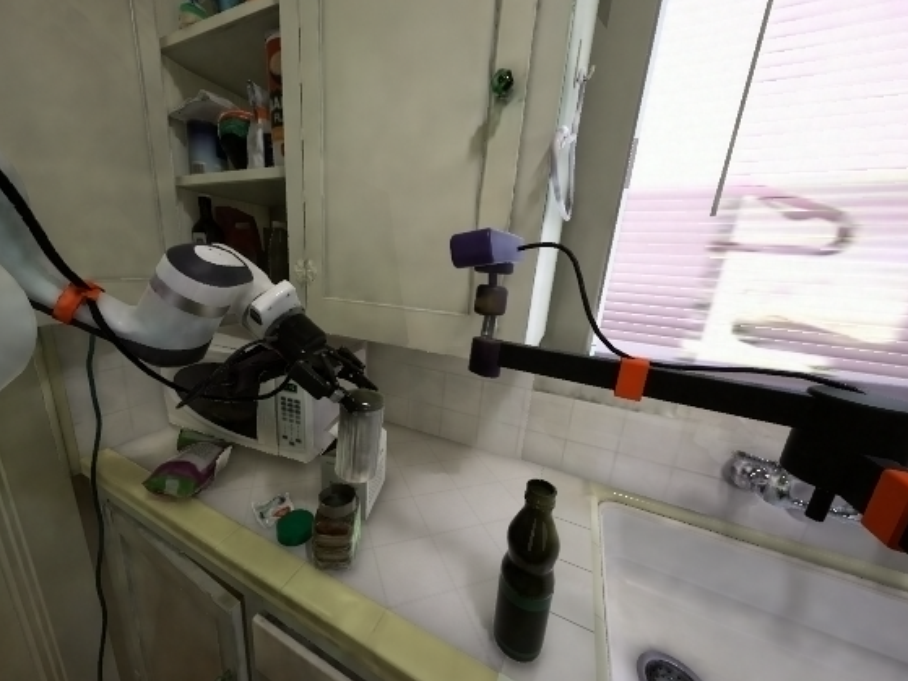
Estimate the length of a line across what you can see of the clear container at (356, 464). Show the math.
Physical size ~ 6.4 cm
Edges: (338, 443), (379, 446)
Size in the image = sqrt((379 - 338)**2 + (446 - 443)**2) = 41 px
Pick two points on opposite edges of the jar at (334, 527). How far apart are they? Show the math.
Physical size ~ 7.9 cm
Edges: (312, 527), (360, 527)
Size in the image = 360 - 312 = 48 px
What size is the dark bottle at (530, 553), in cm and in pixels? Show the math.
Physical size ~ 23.5 cm
Edges: (513, 659), (543, 479)
Size in the image = sqrt((543 - 513)**2 + (659 - 479)**2) = 182 px
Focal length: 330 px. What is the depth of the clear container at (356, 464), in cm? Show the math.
Depth = focal length * physical size / size in the image = 330 * 6.4 / 41 = 51.5 cm
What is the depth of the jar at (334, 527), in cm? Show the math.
Depth = focal length * physical size / size in the image = 330 * 7.9 / 48 = 54.3 cm
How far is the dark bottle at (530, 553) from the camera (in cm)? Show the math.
Depth = focal length * physical size / size in the image = 330 * 23.5 / 182 = 42.6 cm
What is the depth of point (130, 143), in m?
0.707
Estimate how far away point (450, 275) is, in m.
0.538
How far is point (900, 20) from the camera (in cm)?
49.3
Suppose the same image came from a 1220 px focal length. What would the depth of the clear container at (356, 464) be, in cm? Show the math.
Depth = focal length * physical size / size in the image = 1220 * 6.4 / 41 = 190.4 cm
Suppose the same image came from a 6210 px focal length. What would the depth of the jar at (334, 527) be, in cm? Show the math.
Depth = focal length * physical size / size in the image = 6210 * 7.9 / 48 = 1022.1 cm
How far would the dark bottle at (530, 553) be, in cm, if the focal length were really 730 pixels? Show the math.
Depth = focal length * physical size / size in the image = 730 * 23.5 / 182 = 94.3 cm
